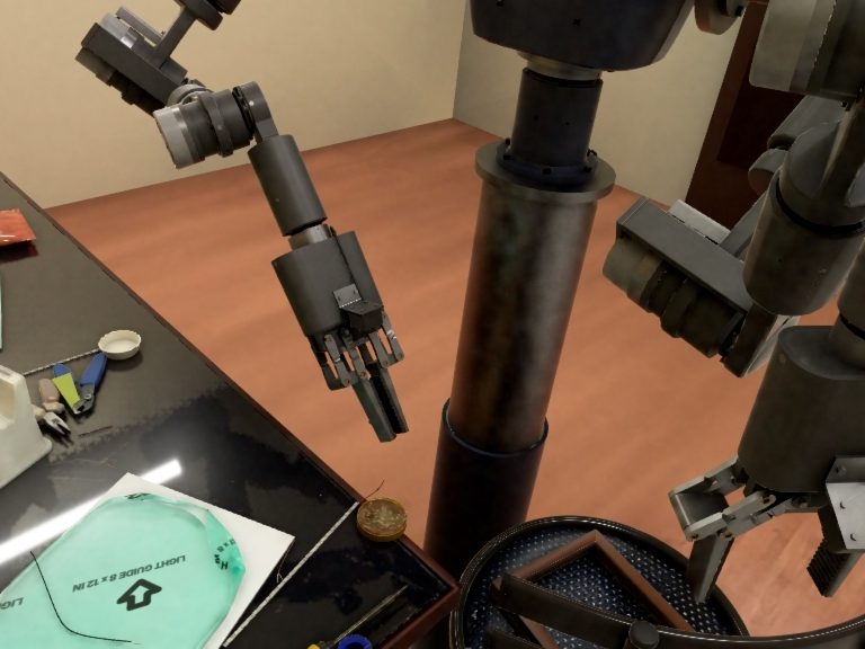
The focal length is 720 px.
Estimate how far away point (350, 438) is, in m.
2.258
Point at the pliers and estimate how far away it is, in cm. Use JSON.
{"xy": [55, 409], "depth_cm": 83.4}
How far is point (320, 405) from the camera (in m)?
2.376
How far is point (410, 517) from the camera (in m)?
2.018
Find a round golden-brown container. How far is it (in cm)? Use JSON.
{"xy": [379, 512], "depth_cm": 76.3}
